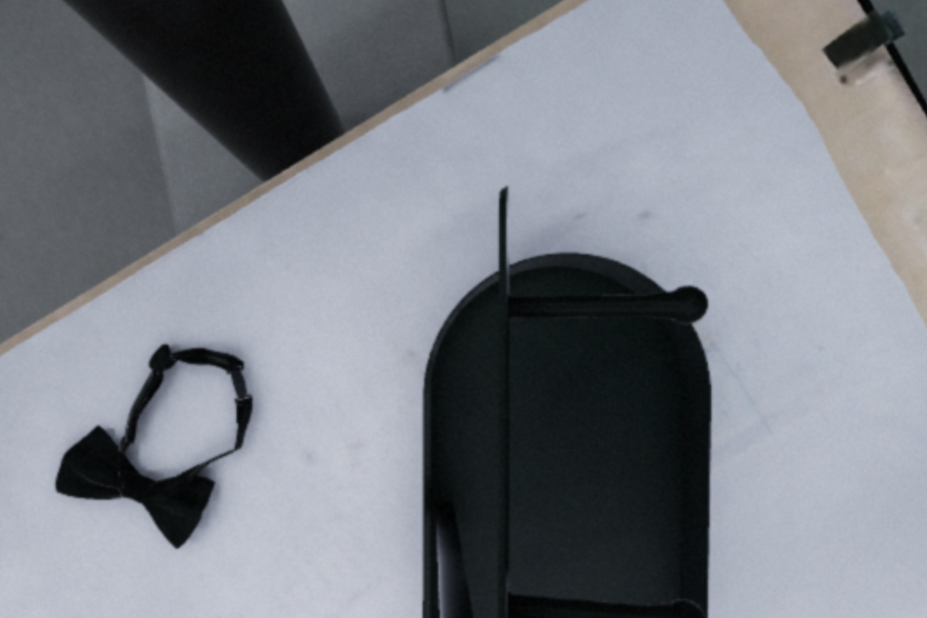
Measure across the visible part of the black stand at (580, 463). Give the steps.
Real size ~ 16.4 cm
Edges: (423, 463), (709, 463)
Apparent size = 709 - 423 = 286 px
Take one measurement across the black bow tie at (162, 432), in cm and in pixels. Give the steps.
Real size ~ 10.9 cm
Edges: (126, 497), (209, 350)
Apparent size = sqrt((209 - 126)**2 + (497 - 350)**2) = 169 px
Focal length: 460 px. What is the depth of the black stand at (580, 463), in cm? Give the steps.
Depth = focal length * real size / apparent size = 460 * 16.4 / 286 = 26.4 cm
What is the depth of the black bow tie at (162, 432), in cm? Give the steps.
Depth = focal length * real size / apparent size = 460 * 10.9 / 169 = 29.7 cm
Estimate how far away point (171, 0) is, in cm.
28.3
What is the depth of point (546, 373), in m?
0.28
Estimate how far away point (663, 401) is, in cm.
28.1
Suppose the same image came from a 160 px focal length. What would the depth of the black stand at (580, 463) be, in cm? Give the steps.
Depth = focal length * real size / apparent size = 160 * 16.4 / 286 = 9.2 cm
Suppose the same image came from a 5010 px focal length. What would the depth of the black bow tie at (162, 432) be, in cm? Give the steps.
Depth = focal length * real size / apparent size = 5010 * 10.9 / 169 = 323.1 cm
